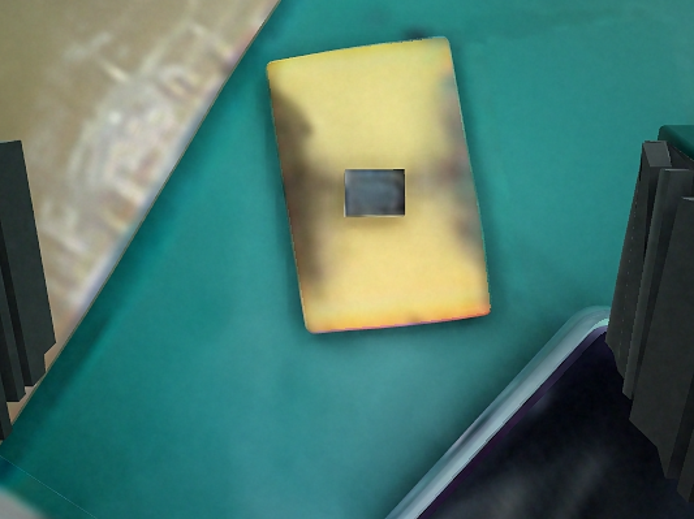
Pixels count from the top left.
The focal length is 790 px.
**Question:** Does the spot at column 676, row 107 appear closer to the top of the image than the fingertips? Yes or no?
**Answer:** Yes

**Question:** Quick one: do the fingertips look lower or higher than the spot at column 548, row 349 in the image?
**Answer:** Higher

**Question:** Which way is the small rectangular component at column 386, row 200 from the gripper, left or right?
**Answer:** Right

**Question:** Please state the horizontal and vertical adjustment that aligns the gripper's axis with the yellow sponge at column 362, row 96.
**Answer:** 0.010m right, 0.013m down

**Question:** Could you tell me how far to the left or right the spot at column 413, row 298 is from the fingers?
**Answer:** 0.020m right

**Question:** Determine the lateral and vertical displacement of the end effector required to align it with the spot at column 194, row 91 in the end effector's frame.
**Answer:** 0.028m left, 0.012m down

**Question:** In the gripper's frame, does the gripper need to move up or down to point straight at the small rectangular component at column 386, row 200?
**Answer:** Down

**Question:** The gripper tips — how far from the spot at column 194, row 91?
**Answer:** 0.107m

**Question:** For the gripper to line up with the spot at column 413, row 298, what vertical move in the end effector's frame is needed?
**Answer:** 0.052m down

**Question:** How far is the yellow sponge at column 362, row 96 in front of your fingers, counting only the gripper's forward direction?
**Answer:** 0.102m

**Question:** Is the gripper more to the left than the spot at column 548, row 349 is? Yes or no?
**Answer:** Yes

